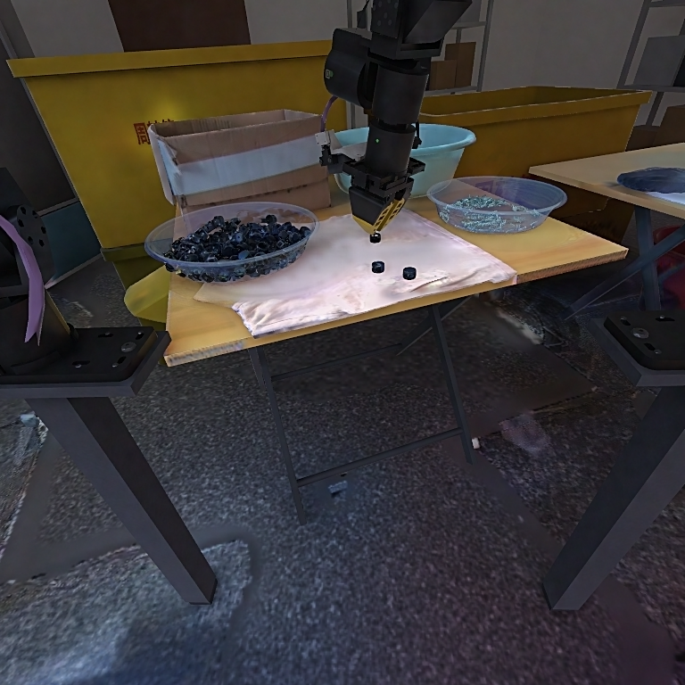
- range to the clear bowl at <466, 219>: 568 mm
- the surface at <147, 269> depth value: 1047 mm
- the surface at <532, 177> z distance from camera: 1093 mm
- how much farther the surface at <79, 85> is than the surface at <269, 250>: 264 mm
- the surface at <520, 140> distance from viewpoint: 1020 mm
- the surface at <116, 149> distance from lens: 875 mm
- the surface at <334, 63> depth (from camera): 449 mm
